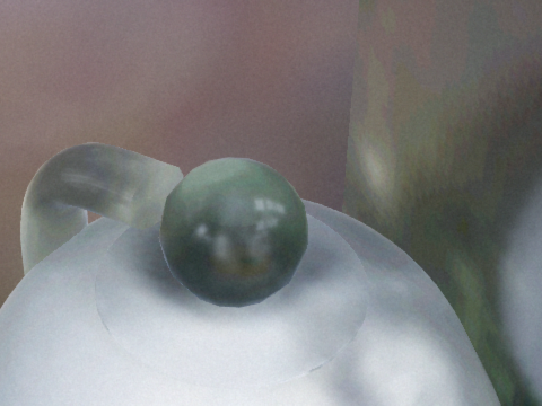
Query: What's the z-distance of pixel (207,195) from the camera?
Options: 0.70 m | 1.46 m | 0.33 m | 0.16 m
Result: 0.33 m
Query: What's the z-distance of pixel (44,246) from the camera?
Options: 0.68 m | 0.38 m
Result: 0.38 m
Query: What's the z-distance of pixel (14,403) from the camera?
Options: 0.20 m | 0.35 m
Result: 0.35 m
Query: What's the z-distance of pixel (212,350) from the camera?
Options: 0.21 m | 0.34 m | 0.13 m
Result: 0.34 m
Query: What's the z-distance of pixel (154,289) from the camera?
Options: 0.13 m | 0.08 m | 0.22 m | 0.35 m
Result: 0.35 m
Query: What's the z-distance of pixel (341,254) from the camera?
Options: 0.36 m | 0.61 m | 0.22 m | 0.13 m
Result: 0.36 m
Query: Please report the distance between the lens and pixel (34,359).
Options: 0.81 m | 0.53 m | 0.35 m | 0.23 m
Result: 0.35 m
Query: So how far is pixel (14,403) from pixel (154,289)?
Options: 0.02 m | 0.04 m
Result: 0.04 m
